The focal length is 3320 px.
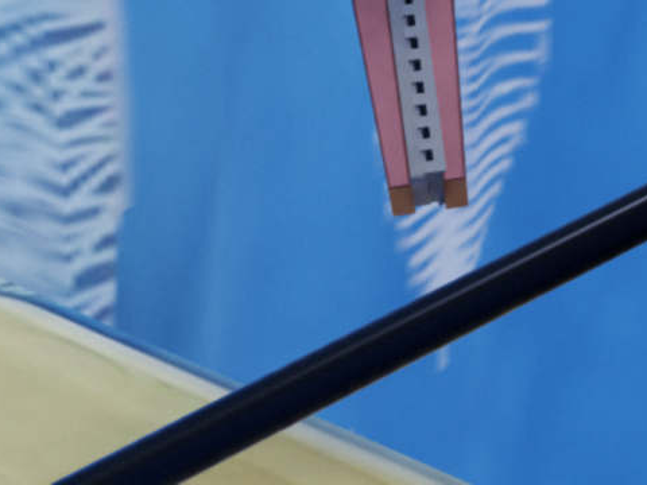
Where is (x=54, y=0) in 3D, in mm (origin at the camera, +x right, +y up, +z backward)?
(-78, 70, -967)

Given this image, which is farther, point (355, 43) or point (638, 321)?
point (638, 321)

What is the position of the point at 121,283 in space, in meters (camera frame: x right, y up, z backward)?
(-0.061, -0.012, -1.003)

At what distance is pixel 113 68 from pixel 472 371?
28.9 centimetres

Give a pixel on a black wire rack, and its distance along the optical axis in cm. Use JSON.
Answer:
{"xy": [411, 334], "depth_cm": 26.0}

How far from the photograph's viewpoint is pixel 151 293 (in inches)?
40.08

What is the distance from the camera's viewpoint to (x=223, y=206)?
1.052 meters

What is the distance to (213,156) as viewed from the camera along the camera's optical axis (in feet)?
3.384

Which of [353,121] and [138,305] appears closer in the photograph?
[138,305]

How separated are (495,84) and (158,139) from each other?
0.233 metres

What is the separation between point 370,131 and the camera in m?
1.122

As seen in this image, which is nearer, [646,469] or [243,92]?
[243,92]

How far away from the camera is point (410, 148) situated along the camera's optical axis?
56.1cm

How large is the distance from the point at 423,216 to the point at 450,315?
35.45 inches

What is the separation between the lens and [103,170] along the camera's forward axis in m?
0.984

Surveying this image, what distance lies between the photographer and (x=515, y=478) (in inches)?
50.23

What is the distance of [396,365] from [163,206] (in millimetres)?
752

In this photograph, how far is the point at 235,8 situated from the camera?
40.57 inches
